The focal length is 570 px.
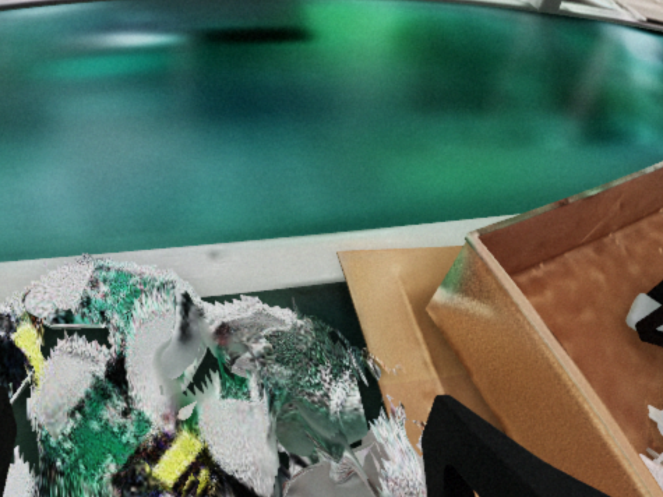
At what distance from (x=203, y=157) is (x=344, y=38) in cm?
25.3

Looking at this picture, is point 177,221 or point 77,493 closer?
point 77,493

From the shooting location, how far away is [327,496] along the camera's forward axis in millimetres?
252

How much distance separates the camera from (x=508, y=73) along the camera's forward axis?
1.978 feet

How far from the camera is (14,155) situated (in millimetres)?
383

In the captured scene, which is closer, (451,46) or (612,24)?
(451,46)

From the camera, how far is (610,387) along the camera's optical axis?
344mm

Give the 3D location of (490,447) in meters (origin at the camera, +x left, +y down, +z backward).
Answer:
(-0.027, 0.033, -0.089)

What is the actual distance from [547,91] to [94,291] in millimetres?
518

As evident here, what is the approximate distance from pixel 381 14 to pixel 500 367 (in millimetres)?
480

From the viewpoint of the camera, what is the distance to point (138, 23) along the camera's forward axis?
0.541 m

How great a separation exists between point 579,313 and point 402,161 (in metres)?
0.185

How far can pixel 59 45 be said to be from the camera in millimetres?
492

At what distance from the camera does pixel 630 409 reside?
33.5 cm

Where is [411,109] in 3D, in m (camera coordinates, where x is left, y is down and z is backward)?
(-0.075, -0.126, -0.513)

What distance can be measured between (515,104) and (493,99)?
0.086 feet

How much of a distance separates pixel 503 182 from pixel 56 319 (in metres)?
0.361

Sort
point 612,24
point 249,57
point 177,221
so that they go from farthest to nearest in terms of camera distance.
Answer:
1. point 612,24
2. point 249,57
3. point 177,221

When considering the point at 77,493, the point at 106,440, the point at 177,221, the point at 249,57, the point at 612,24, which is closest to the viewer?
the point at 77,493

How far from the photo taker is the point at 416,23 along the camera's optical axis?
64.3 centimetres

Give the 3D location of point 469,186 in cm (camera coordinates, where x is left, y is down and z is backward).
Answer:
(-11.4, -4.9, -45.5)

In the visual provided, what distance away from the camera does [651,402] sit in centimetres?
34.1

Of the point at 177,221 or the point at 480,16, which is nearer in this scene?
the point at 177,221
